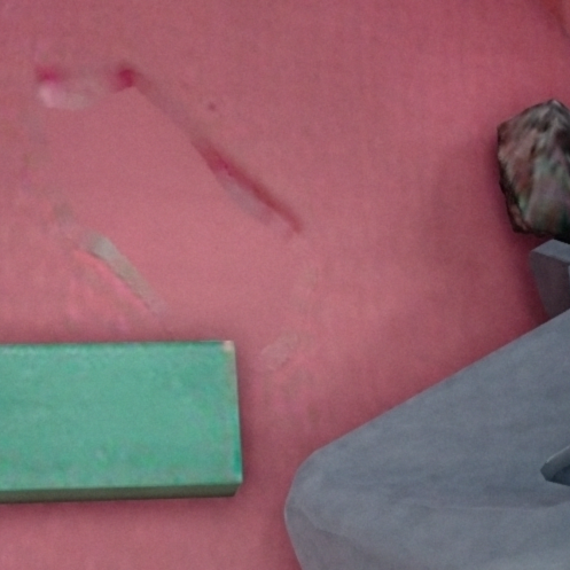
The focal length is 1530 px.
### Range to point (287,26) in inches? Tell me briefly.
Approximately 13.4 inches.

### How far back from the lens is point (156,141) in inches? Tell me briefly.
12.9 inches.

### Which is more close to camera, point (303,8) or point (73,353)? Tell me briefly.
Closer: point (73,353)

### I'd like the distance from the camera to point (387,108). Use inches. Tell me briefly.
13.3 inches from the camera.

